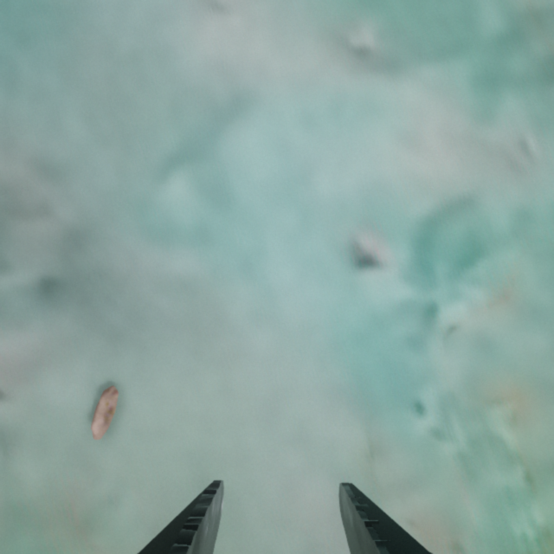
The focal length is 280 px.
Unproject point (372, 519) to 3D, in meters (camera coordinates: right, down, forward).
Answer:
(0.017, 0.044, 0.052)

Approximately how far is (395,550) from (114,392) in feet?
0.320

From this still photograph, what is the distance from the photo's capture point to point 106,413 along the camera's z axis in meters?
0.102

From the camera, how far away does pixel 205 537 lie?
0.172 feet

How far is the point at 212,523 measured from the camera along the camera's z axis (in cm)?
5.8

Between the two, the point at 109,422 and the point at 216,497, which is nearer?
the point at 216,497

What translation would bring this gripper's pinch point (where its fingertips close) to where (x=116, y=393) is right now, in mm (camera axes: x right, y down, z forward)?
(-60, -11, 33)

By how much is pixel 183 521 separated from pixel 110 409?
66 millimetres

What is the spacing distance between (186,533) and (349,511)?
0.034 m

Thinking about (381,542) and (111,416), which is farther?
(111,416)

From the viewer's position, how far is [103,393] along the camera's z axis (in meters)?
0.103

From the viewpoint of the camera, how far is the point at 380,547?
0.145 ft

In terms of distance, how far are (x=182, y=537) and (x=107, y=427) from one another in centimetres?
7.4

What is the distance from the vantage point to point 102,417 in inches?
3.99

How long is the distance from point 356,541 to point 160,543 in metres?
0.037

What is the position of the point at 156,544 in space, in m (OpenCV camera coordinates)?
(-0.019, 0.042, 0.045)

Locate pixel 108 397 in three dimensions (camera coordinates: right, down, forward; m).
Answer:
(-0.061, 0.043, 0.102)

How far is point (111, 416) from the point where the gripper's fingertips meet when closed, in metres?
0.069

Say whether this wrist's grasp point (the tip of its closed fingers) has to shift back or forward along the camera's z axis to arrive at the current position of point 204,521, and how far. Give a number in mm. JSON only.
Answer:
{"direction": "back", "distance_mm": 18}

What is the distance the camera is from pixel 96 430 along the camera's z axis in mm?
100

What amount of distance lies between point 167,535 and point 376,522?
0.119 ft

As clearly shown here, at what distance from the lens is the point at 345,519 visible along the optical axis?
6.3cm

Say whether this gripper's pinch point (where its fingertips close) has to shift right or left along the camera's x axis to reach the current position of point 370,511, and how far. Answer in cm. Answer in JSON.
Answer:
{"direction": "right", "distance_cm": 1.7}

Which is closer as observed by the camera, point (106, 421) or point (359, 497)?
point (359, 497)

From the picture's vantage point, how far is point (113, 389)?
0.103 metres
